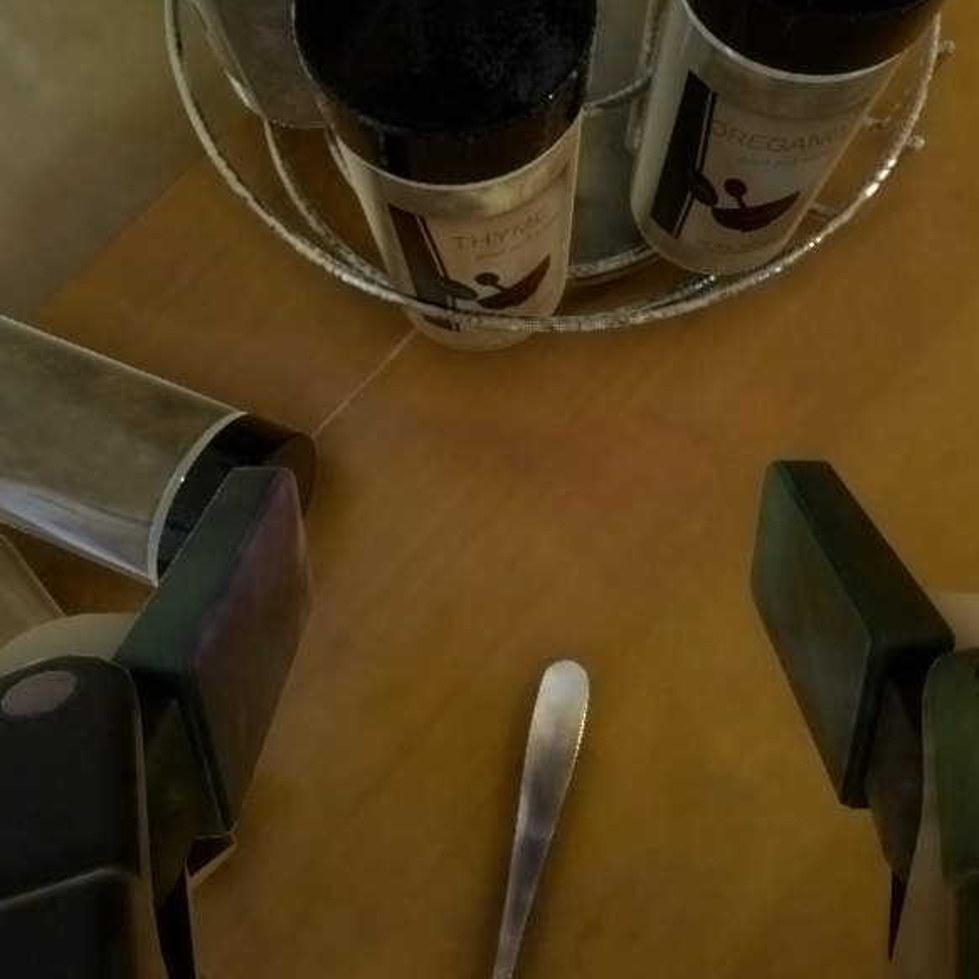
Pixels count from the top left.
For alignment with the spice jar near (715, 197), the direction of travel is right.
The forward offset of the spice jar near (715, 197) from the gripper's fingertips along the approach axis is 8 centimetres.
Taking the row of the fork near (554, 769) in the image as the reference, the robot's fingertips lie above it.
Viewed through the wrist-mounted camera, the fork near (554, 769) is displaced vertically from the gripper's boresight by 9 centimetres down.
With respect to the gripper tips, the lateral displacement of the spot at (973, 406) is 11 centimetres to the right.
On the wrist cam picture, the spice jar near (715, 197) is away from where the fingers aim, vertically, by 3 centimetres up.
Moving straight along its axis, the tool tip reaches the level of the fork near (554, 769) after 5 centimetres.
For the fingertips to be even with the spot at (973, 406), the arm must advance 10 centimetres.
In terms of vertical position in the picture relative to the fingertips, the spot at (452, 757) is further down.
